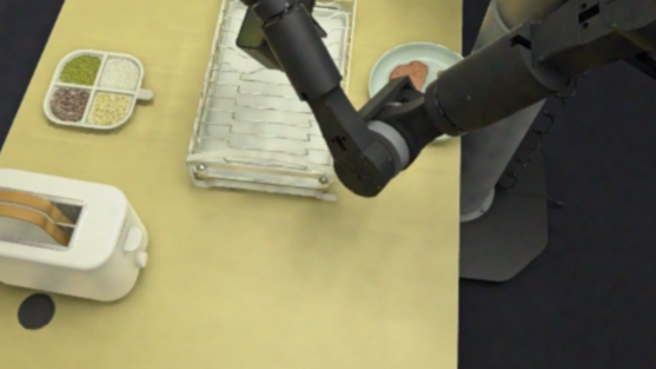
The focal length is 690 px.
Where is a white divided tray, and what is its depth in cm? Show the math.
Location: (100, 92)
Opposite edges: (50, 84), (152, 96)
Apparent size = sqrt((152 - 50)^2 + (96 - 84)^2) = 103 px
Real size: about 18.3 cm
Depth = focal length * real size / apparent size = 690 * 18.3 / 103 = 122.6 cm
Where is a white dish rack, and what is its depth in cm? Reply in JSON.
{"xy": [330, 176], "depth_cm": 109.1}
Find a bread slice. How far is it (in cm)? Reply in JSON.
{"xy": [57, 216], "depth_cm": 95.0}
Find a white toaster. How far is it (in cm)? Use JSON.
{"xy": [108, 271], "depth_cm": 95.6}
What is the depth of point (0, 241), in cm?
93.3
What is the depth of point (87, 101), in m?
1.216
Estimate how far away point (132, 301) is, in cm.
105.7
